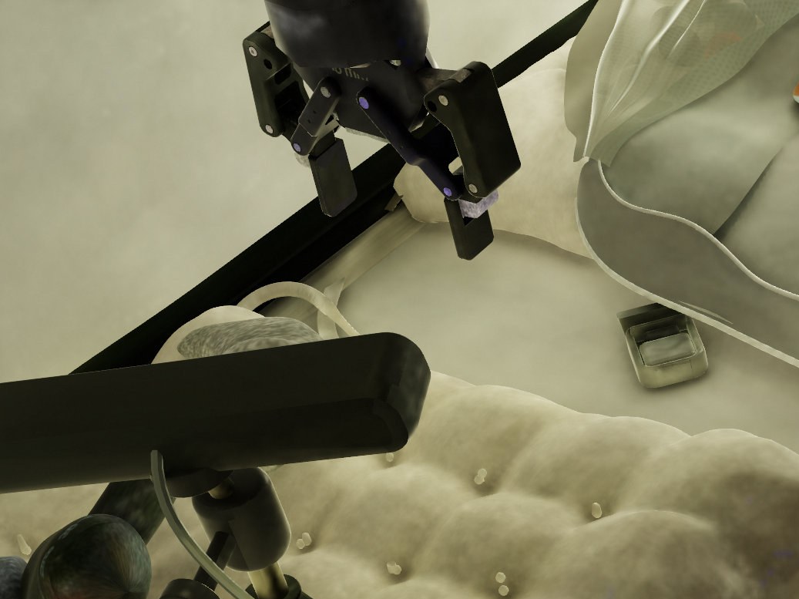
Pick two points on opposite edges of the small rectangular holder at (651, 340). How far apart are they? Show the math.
Physical size: about 4.0 cm
Opposite edges: (629, 354), (697, 331)
Size in pixels = sqrt((697 - 629)^2 + (354 - 331)^2) = 72 px
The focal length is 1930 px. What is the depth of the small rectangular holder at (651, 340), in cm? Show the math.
Distance = focal length * physical size / size in pixels = 1930 * 4.0 / 72 = 107.2 cm
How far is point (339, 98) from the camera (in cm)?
93.3
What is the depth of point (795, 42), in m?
1.179
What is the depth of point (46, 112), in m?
1.034
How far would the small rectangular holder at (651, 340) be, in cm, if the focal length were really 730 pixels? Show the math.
Distance = focal length * physical size / size in pixels = 730 * 4.0 / 72 = 40.6 cm
